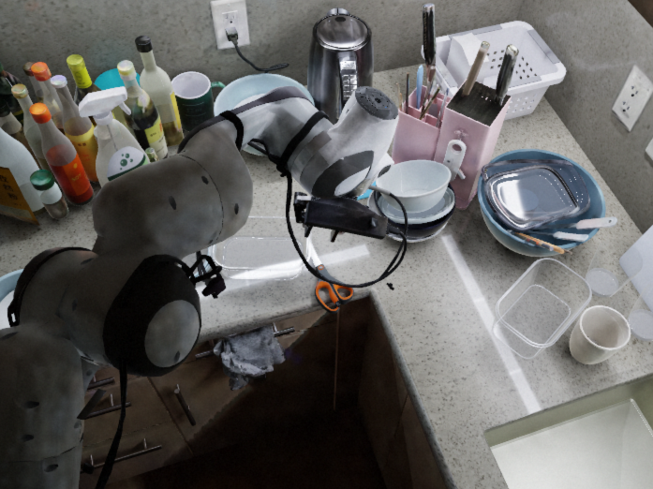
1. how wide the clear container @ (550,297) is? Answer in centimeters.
about 13 cm
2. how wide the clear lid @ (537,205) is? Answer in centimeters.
about 17 cm
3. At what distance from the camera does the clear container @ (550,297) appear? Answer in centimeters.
about 126 cm
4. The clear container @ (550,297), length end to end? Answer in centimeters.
about 20 cm
